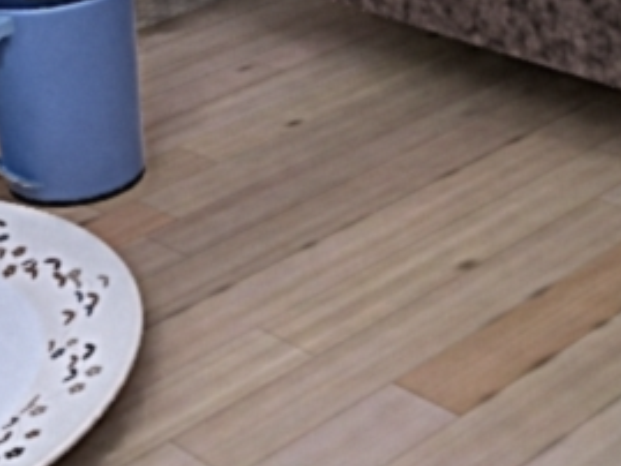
Pixel <511, 111> is at a depth of 29.2 inches.
In this image, the depth of pixel <266, 241> is roughly 24.9 inches.
The distance between the lens and pixel <562, 12> is 26.4 inches.
The blue mug seen at <61, 148> lies at roughly 26.0 inches from the camera.
The segment joining the blue mug seen at <61, 148> and pixel <51, 241> has a length of 3.0 inches.
By my estimate, pixel <465, 464> is 19.0 inches from the camera.
The distance between the lens and pixel <51, 241> is 23.5 inches.
Seen from the camera, of pixel <130, 451> and pixel <188, 250> the further one is pixel <188, 250>.
